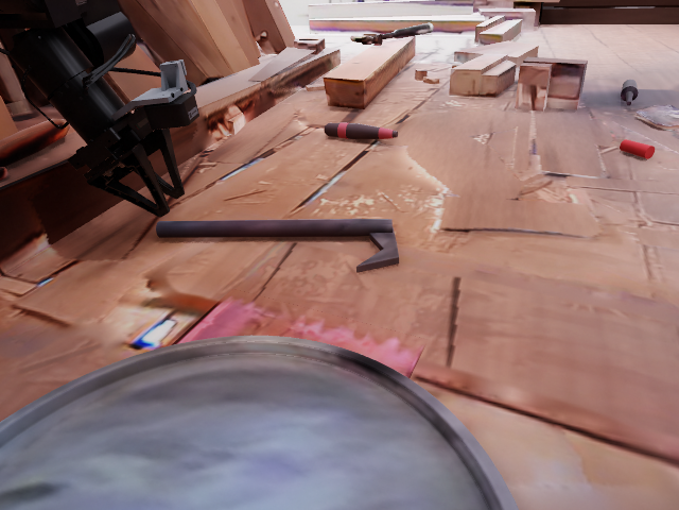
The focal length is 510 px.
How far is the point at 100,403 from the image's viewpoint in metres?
0.358

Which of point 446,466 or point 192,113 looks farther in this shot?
point 192,113

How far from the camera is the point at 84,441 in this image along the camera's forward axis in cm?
32.8

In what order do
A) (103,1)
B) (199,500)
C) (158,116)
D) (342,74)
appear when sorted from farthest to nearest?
(342,74)
(103,1)
(158,116)
(199,500)

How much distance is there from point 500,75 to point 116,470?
3.614 ft

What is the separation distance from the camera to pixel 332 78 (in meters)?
1.077

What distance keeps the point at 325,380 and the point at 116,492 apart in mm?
148

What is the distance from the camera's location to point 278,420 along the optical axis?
33.8cm

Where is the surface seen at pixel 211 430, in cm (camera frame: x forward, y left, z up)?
(33.2, 8.3, -11.5)

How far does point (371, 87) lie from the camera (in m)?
1.129

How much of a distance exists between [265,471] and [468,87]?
1.043 meters

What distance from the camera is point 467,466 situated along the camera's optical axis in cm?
30.2

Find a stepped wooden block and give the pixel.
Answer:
(487, 72)

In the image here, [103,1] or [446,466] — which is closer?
[446,466]

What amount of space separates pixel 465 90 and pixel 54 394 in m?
1.049

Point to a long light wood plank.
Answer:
[389, 60]

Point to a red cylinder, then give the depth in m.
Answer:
[631, 146], 0.774 m

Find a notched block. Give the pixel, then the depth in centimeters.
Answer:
(557, 85), 102.0 centimeters

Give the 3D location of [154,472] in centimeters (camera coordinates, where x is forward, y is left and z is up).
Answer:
(30.5, 11.1, -13.0)

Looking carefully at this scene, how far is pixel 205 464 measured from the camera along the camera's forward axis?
30.9 cm

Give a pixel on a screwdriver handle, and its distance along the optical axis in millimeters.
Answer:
(379, 134), 863 millimeters

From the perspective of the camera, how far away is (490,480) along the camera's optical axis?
283 mm
